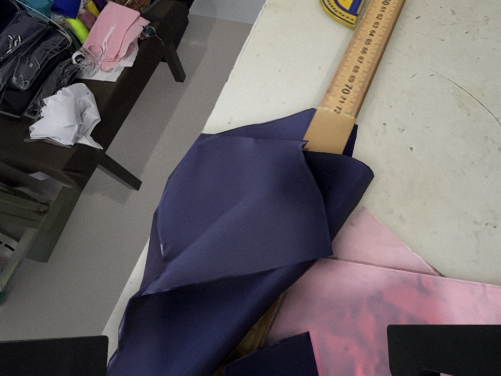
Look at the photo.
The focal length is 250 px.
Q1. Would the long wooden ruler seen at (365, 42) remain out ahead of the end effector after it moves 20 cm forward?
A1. no

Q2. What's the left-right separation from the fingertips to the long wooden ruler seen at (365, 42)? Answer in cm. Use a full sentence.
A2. The left-right offset of the long wooden ruler seen at (365, 42) with respect to the end effector is 9 cm right.

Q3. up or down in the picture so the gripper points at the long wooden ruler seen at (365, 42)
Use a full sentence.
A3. In my own camera frame, to point at the long wooden ruler seen at (365, 42) I have to go up.

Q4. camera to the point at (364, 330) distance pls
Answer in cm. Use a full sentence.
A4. The z-distance from the camera to the point at (364, 330) is 13 cm.

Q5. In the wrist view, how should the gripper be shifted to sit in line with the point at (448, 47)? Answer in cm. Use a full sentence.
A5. In the wrist camera view, aligning the jaws with the point at (448, 47) takes a move of 16 cm right and 18 cm up.

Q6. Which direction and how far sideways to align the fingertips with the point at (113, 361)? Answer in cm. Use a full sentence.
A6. The left-right offset of the point at (113, 361) with respect to the end effector is 7 cm left.

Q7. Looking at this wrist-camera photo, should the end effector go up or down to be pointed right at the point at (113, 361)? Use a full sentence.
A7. Per the wrist feed, pointing the jaws at the point at (113, 361) needs a move down.

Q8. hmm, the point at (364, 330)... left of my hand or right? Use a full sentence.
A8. With respect to the fingers, the point at (364, 330) is located on the right.

